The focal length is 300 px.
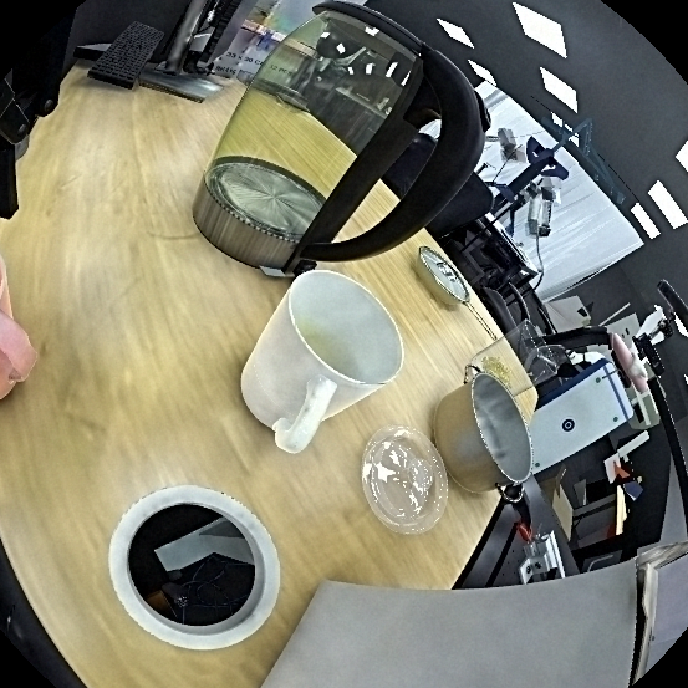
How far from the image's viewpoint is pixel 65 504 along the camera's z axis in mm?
88

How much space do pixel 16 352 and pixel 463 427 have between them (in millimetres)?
298

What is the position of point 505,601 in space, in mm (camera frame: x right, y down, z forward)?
(52, 82, 62)

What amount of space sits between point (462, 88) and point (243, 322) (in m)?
0.22

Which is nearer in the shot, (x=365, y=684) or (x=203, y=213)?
(x=365, y=684)

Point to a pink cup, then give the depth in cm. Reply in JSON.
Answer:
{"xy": [4, 346], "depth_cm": 6.2}

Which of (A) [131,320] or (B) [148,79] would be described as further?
(B) [148,79]

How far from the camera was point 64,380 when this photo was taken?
118 millimetres

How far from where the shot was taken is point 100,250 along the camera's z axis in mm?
170

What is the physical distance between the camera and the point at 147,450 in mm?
132

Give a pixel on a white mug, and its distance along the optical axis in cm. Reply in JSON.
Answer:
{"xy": [336, 366], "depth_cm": 21.3}

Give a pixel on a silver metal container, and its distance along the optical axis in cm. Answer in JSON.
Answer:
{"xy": [488, 457], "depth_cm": 22.0}

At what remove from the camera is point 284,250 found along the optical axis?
0.25m

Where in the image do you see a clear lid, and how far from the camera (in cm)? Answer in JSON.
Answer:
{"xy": [414, 499], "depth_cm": 20.9}

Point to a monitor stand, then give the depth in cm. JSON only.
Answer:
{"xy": [200, 91], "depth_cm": 43.7}

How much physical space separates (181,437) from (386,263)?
1.164 ft

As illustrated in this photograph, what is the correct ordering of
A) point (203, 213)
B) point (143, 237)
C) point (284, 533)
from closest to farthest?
point (284, 533)
point (143, 237)
point (203, 213)

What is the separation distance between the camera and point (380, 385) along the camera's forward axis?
0.14m

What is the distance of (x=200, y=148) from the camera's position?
323 millimetres

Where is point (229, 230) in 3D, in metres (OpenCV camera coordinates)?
(-0.095, -0.095, 0.228)

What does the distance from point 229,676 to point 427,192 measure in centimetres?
30.3

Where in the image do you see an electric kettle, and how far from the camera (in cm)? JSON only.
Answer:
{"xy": [355, 102], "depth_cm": 15.4}

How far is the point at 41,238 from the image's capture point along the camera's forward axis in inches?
5.45
